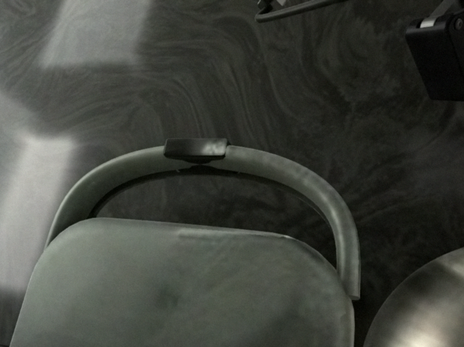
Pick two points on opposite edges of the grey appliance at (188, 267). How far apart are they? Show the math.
Physical size ≈ 21.4 cm
Endpoints: (34, 267), (360, 267)
Size in pixels = 360 - 34 = 326 px
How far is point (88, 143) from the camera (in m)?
0.416
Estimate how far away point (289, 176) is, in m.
0.236
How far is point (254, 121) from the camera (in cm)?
35.0
